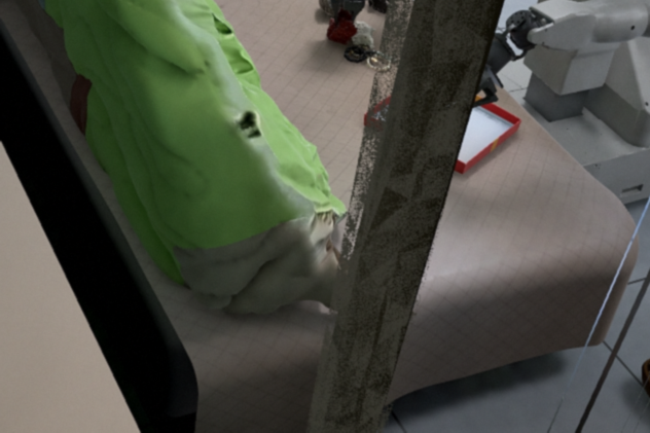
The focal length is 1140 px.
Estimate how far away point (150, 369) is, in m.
2.159
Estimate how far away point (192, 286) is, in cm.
199.3
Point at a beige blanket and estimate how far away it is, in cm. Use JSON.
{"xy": [297, 266], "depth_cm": 195.5}
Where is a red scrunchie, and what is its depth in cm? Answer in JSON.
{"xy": [340, 30], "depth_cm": 282.6}
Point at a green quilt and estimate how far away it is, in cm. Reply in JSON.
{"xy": [183, 67], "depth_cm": 187.2}
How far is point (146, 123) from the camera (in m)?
1.927
